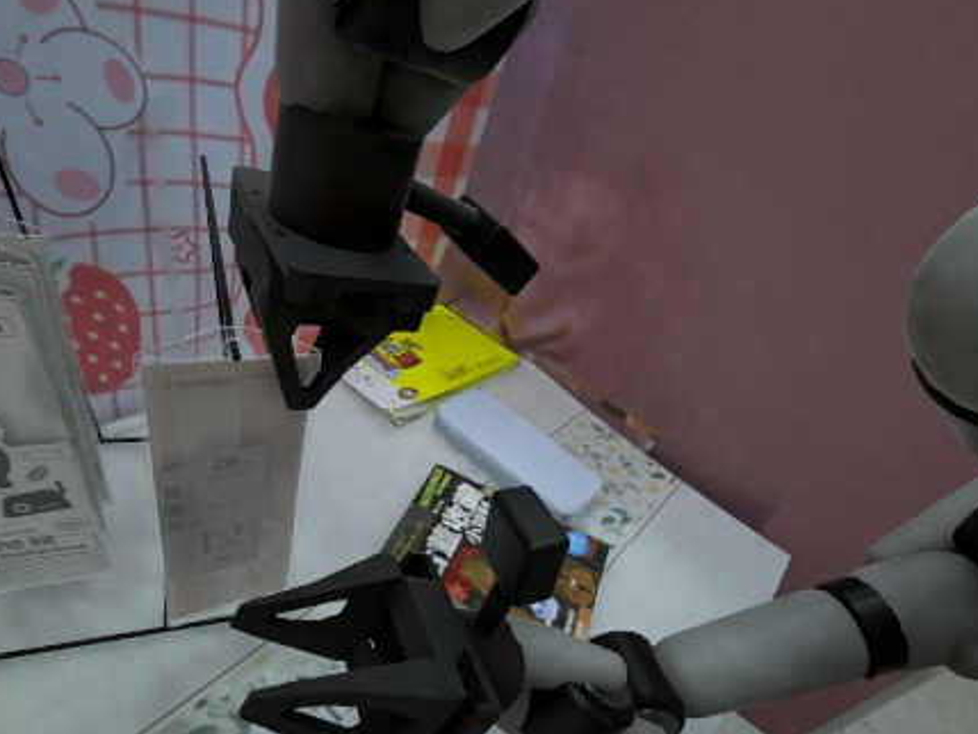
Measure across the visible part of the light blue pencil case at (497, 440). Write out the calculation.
Actual span ≈ 20.4 cm
Opposite edges: (444, 401), (585, 505)
Span in the image = √((585 − 444)² + (505 − 401)²) = 175 px
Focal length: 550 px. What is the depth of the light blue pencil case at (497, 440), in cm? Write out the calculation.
Distance = focal length × actual span / span in the image = 550 × 20.4 / 175 = 64.1 cm
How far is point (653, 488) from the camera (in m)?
0.686
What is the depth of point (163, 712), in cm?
37.8
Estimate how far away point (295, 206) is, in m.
0.215
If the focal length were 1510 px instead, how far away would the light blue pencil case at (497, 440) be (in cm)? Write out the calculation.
Distance = focal length × actual span / span in the image = 1510 × 20.4 / 175 = 176.0 cm
